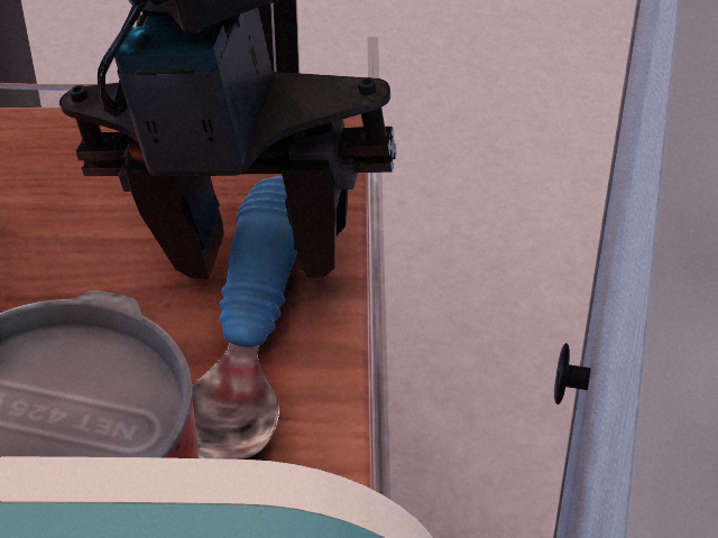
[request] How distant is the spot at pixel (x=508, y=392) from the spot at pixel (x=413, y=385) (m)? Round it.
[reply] 0.1
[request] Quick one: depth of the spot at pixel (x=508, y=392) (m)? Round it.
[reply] 1.4
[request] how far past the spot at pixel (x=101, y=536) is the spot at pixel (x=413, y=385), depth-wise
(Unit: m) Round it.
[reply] 1.2
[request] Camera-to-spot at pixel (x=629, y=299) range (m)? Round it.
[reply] 0.3
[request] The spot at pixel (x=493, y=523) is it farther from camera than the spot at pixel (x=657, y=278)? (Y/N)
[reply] Y
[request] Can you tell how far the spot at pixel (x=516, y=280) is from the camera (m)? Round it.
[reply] 1.5
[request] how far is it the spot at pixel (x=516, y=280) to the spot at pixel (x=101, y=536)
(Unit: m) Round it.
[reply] 1.3
